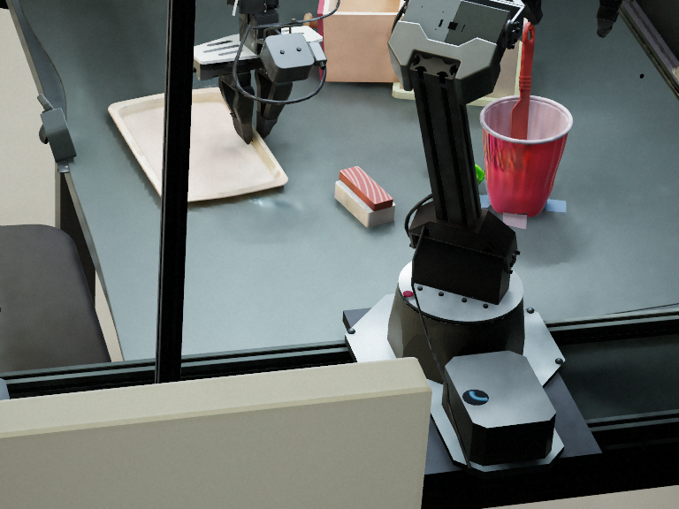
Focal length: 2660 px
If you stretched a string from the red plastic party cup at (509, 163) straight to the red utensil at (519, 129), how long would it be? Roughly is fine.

5 centimetres

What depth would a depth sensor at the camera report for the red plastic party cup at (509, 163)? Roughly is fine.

285 centimetres

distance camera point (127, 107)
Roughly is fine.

303 centimetres

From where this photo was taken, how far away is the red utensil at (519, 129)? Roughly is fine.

289 centimetres

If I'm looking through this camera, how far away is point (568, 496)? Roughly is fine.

265 centimetres

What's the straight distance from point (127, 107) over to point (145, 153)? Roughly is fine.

9 centimetres

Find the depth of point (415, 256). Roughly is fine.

253 centimetres

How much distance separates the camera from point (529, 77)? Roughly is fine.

289 centimetres

